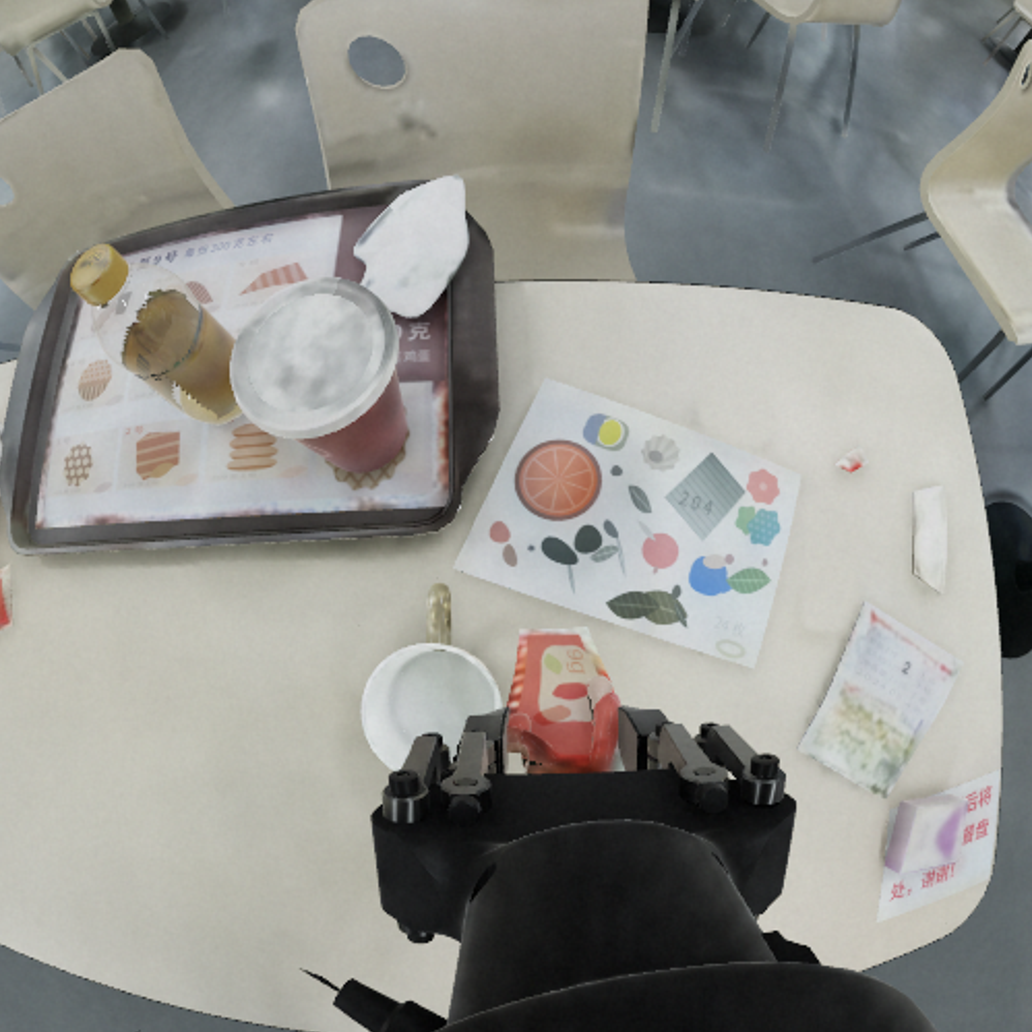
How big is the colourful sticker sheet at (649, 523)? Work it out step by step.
Physical size ~ 21.0 cm
Edges: (498, 473), (781, 567)
Apparent size = sqrt((781 - 498)**2 + (567 - 473)**2) = 298 px
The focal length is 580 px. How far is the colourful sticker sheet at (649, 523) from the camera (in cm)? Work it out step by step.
Distance = focal length * physical size / apparent size = 580 * 21.0 / 298 = 40.9 cm
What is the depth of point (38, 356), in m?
0.37
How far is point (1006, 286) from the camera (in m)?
0.83
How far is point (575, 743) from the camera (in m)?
0.21
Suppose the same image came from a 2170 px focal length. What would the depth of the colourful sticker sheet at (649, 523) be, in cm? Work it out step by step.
Distance = focal length * physical size / apparent size = 2170 * 21.0 / 298 = 152.9 cm
